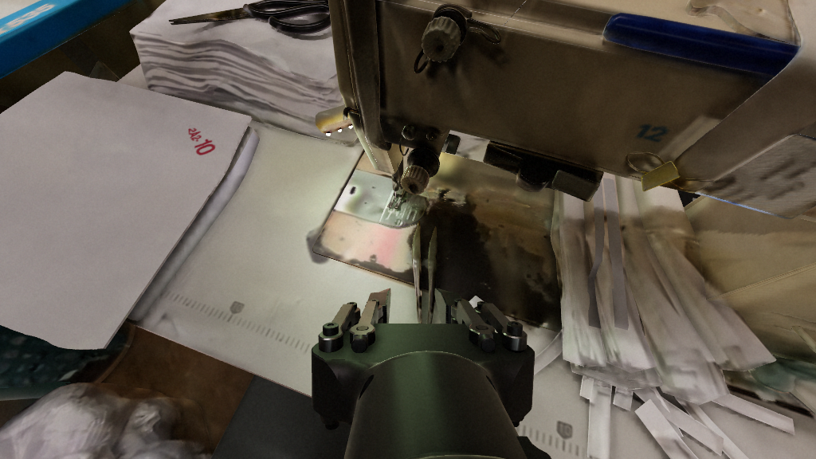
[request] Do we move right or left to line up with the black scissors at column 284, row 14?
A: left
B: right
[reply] A
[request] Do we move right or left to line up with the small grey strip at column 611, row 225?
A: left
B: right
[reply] B
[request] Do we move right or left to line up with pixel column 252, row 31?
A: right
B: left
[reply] B
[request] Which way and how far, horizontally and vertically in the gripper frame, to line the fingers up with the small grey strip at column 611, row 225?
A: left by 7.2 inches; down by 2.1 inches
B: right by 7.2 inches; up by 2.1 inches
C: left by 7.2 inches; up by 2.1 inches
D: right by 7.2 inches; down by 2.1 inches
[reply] B
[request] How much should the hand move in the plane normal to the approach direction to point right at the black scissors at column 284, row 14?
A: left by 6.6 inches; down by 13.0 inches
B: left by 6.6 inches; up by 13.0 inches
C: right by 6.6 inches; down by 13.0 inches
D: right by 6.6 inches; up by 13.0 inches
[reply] B
